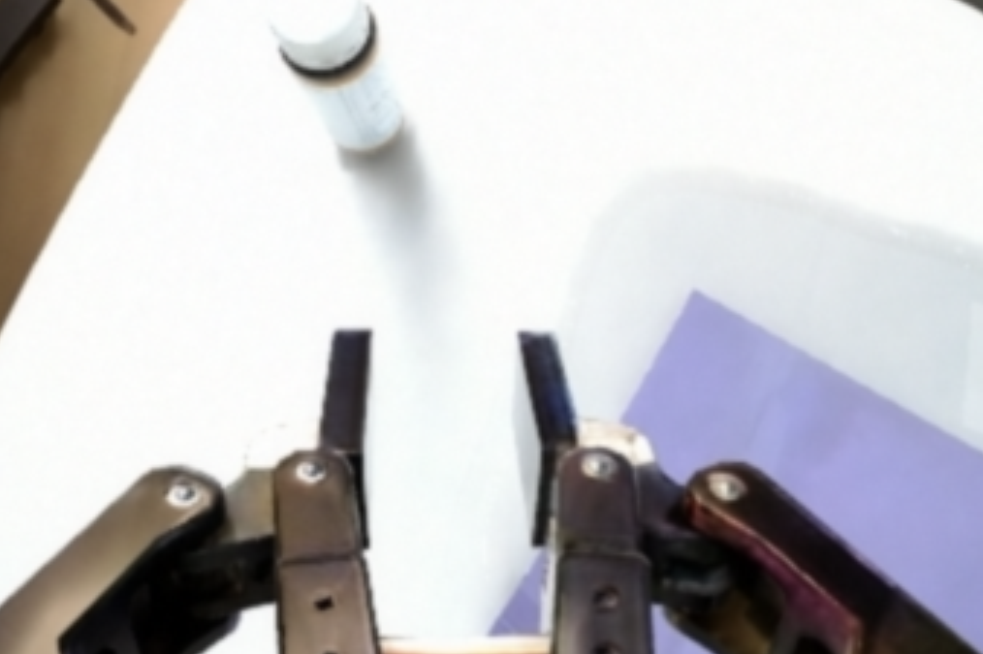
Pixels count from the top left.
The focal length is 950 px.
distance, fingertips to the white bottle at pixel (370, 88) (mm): 79
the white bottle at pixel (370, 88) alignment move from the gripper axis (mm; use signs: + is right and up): -16, 35
